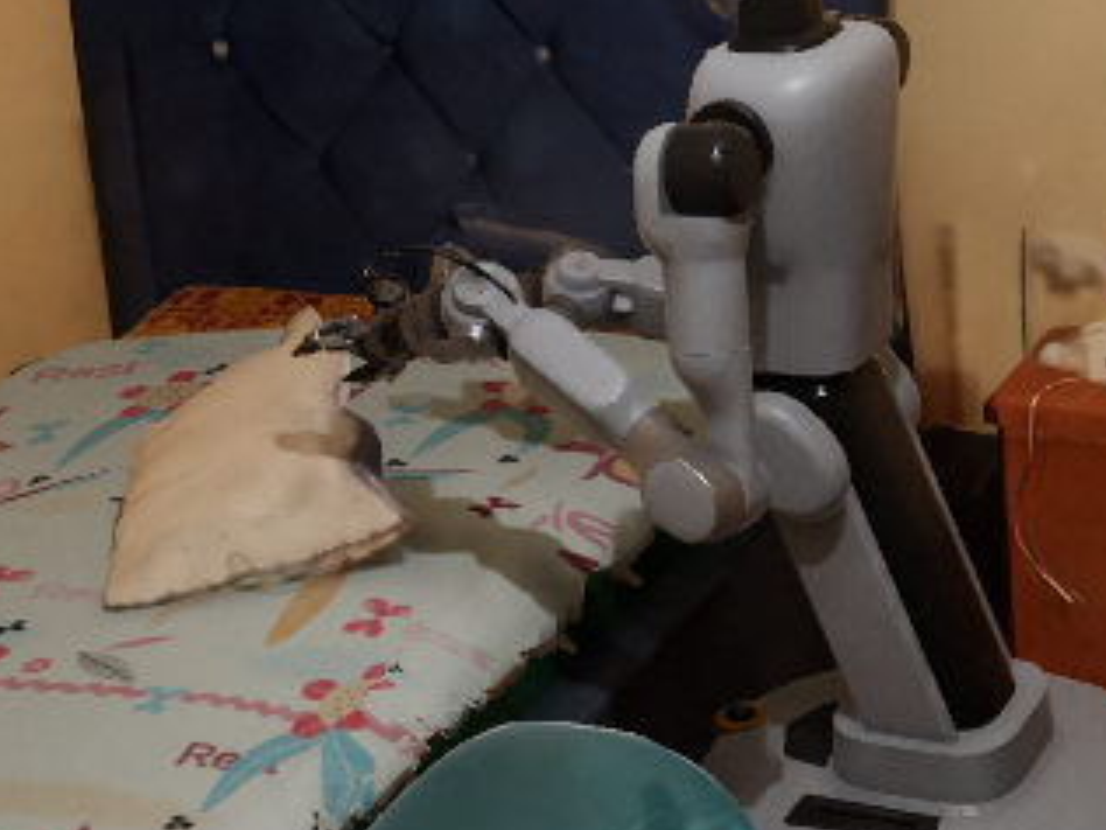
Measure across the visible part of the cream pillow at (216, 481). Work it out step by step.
Actual size: about 33.5 cm
Edges: (112, 525), (365, 420)
Size in pixels = sqrt((365 - 112)^2 + (525 - 420)^2) = 274 px
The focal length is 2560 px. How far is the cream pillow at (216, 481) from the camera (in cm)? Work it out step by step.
Depth = focal length * actual size / size in pixels = 2560 * 33.5 / 274 = 313.0 cm
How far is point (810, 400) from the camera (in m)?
2.913
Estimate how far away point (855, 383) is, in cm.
293.5
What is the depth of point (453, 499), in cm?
326.9
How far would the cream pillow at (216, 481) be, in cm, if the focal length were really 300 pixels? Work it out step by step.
Depth = focal length * actual size / size in pixels = 300 * 33.5 / 274 = 36.7 cm
